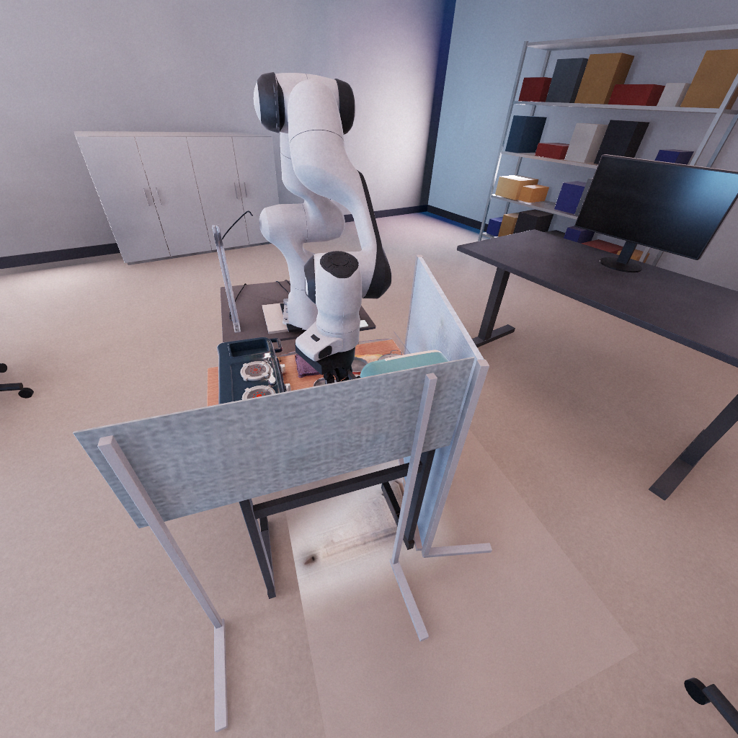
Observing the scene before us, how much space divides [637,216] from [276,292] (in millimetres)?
1784

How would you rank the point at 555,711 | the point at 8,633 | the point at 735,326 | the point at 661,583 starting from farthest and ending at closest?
the point at 735,326 > the point at 661,583 > the point at 8,633 > the point at 555,711

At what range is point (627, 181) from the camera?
1705 mm

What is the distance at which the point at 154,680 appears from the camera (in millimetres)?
1013

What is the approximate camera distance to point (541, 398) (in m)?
2.095

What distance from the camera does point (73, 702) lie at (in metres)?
0.969

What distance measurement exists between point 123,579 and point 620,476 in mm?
2119

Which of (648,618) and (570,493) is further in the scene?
(570,493)

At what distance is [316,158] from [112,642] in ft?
4.873

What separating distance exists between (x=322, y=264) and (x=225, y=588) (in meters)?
1.196

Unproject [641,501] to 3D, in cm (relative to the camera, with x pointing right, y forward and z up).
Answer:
(122.1, 156.3, -59.4)

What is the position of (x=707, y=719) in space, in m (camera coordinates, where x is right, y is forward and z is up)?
(0.974, 1.002, -1.009)

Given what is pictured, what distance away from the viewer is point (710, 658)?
111.7 cm

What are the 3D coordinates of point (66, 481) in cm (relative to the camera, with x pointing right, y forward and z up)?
(-131.1, 150.9, -48.6)

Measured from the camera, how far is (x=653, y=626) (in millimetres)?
1179

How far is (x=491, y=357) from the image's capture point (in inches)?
95.16

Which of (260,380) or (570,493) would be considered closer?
(260,380)

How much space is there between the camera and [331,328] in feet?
2.183

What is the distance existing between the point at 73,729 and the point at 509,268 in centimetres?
228.0

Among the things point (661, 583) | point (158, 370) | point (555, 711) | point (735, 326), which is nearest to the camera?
point (555, 711)

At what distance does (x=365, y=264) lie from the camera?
0.700m

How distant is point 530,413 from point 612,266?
2.897 feet

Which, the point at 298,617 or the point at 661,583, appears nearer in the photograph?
the point at 298,617
